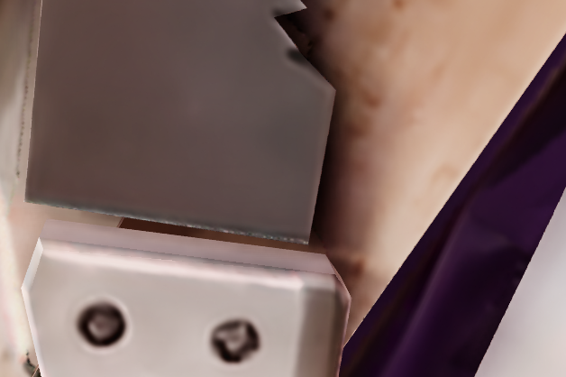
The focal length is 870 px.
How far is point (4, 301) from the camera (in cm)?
18.8
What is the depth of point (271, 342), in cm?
17.6
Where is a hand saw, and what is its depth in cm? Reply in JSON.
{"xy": [167, 16], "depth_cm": 16.6}
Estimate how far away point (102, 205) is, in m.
0.177
